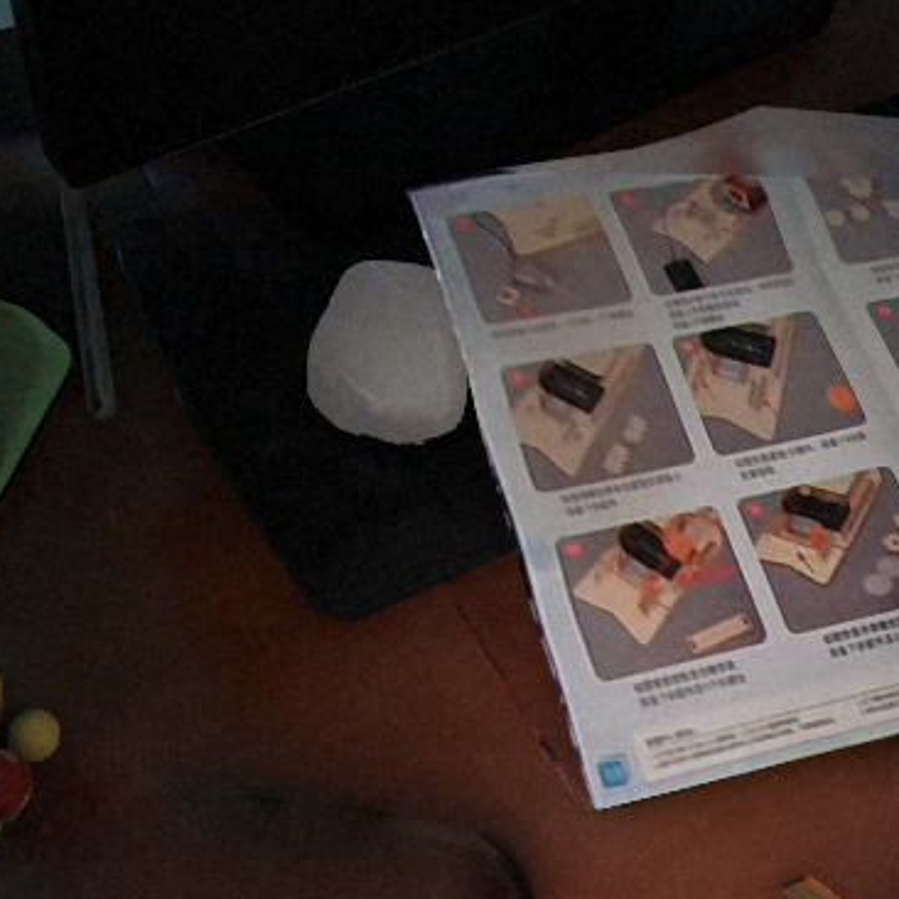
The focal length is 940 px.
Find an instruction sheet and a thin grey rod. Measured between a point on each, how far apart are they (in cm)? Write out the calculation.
Instruction sheet: at (716, 384), depth ≈ 31.6 cm
Thin grey rod: at (79, 268), depth ≈ 37.5 cm
Gap in the image plane ≈ 23.4 cm
Depth gap = 37.5 - 31.6 = 5.9 cm
Total distance = √(gap in the image plane² + depth gap²) = √(23.4² + 5.9²) = 24.1 cm
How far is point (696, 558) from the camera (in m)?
0.292
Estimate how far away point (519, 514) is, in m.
0.293
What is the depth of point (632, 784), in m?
0.266
